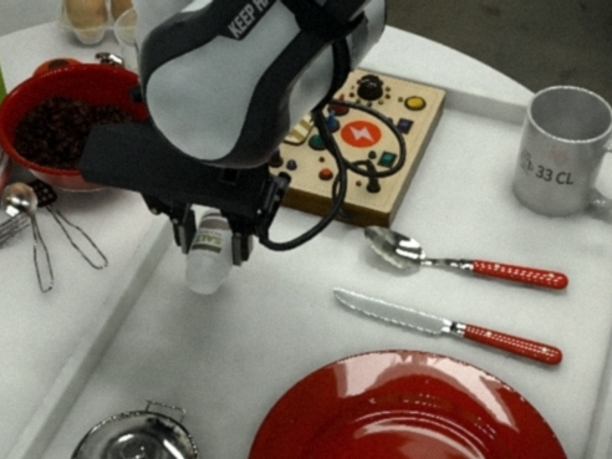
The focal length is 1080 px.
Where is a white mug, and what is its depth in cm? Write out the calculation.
Position in the image: (556, 176)
Edges: (567, 216), (593, 93)
Size in pixels = √((593 - 567)² + (216 - 93)²) = 126 px
Real size ≈ 11.8 cm
Depth = focal length · real size / size in pixels = 1080 · 11.8 / 126 = 101.1 cm
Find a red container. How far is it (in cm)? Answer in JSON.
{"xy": [75, 78], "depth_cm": 109.4}
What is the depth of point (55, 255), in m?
1.01
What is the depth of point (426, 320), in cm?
95.7
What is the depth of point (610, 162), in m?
1.10
